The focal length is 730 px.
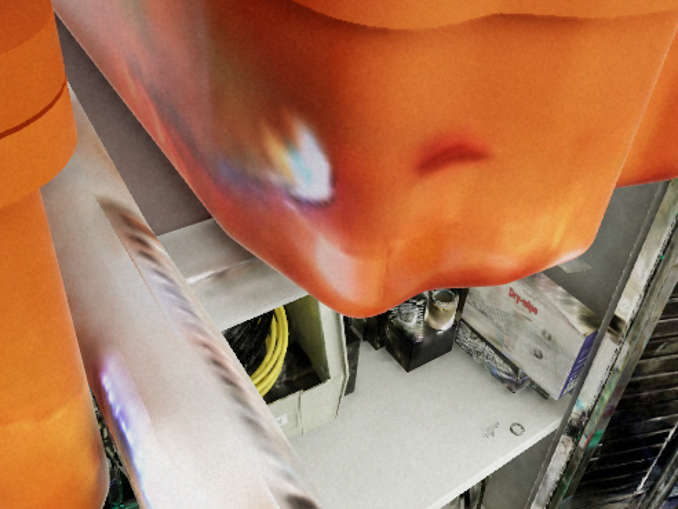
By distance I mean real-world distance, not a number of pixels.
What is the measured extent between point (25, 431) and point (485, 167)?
0.556ft

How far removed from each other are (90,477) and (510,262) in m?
0.174

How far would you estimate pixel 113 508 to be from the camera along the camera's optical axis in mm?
647

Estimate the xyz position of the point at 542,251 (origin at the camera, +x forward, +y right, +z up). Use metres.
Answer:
(0.298, 0.085, 0.001)

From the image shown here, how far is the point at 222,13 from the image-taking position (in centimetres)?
25.1

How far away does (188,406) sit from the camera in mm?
201

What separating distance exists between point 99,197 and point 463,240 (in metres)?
0.135

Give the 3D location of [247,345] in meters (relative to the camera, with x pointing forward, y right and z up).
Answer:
(0.707, -0.086, -0.088)

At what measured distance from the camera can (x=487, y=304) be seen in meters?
0.813

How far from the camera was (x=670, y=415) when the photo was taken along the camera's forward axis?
0.804m

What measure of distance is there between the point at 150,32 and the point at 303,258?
0.395ft

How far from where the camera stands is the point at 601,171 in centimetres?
28.5

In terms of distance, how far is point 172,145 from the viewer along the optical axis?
13.31 inches

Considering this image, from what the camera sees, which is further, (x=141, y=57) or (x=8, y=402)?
(x=141, y=57)

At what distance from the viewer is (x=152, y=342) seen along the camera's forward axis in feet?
0.716

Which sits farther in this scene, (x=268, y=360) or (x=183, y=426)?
(x=268, y=360)

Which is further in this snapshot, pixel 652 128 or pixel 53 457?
pixel 652 128
